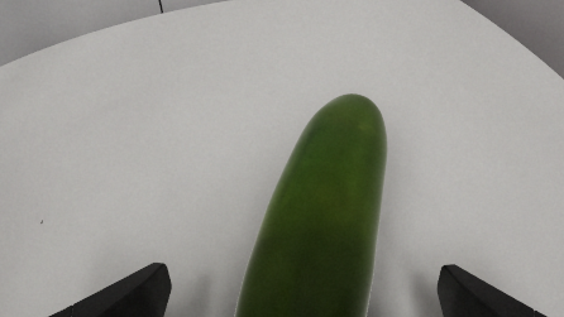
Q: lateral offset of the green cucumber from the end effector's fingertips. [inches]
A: right 0.2 inches
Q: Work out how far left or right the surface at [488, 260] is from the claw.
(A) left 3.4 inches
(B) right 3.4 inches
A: B
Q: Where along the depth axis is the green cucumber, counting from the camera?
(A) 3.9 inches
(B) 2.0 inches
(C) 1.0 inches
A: A
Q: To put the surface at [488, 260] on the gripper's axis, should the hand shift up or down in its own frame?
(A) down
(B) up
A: A
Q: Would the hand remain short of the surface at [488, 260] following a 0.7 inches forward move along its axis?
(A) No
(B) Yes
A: B
